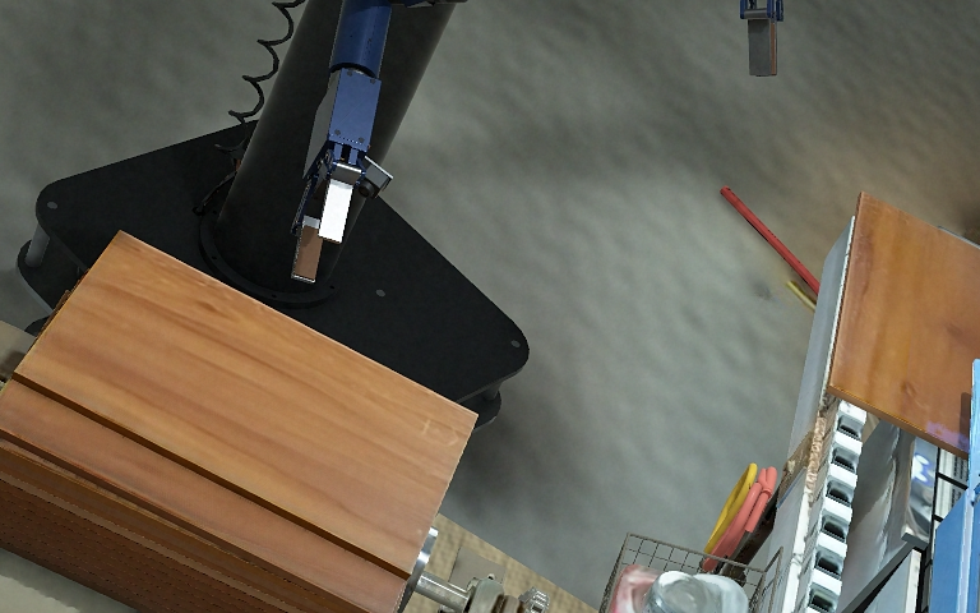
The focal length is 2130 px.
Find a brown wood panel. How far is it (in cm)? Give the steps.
Location: (198, 369)
Endpoints: (64, 304), (443, 497)
Size in the image = sqrt((443 - 64)**2 + (497 - 304)**2) = 425 px
True size ~ 36.7 cm
Depth = focal length * true size / size in the image = 2130 * 36.7 / 425 = 183.9 cm
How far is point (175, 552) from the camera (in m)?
1.740
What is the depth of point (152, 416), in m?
1.776
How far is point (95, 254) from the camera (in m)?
2.587
